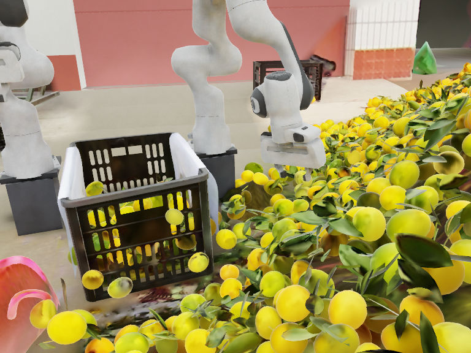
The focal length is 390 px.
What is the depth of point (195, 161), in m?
1.053
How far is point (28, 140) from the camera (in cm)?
124.1
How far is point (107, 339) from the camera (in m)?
0.784
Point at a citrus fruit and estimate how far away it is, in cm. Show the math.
Pixel: (125, 285)
Edges: (113, 280), (127, 294)
Apparent size = √((127 - 113)² + (294 - 280)²) = 20 px
Physical size ≈ 4.5 cm
Distance from the camera = focal length × physical size / apparent size = 390 × 4.5 / 20 = 87.8 cm
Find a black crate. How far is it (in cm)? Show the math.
Pixel: (149, 222)
Edges: (68, 225), (208, 192)
Apparent size = √((208 - 68)² + (225 - 192)²) = 144 px
Physical size ≈ 33.5 cm
Distance from the camera = focal length × physical size / apparent size = 390 × 33.5 / 144 = 90.7 cm
